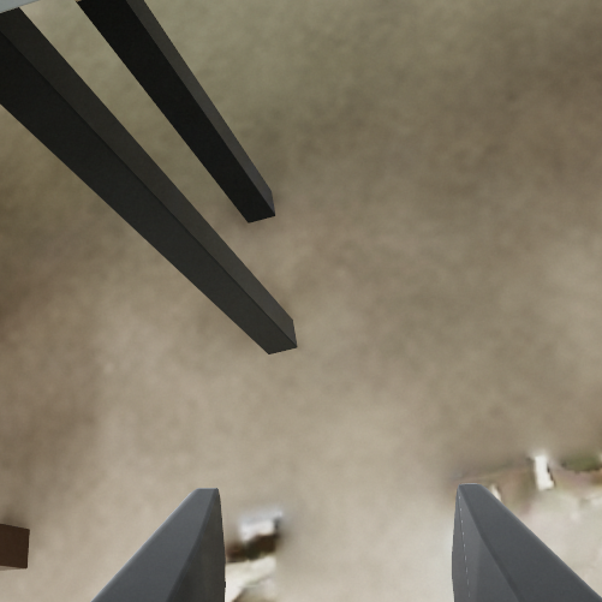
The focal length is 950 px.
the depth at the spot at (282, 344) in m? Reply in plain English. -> Estimated at 1.188 meters.
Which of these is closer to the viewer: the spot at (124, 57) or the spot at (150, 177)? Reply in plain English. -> Should be the spot at (150, 177).
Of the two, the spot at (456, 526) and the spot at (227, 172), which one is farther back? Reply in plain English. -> Farther: the spot at (227, 172)
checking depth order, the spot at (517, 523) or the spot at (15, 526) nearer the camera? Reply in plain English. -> The spot at (517, 523) is closer to the camera.
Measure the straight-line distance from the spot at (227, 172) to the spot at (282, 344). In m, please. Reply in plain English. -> roughly 0.222 meters
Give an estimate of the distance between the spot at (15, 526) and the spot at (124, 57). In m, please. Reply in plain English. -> 0.612 meters
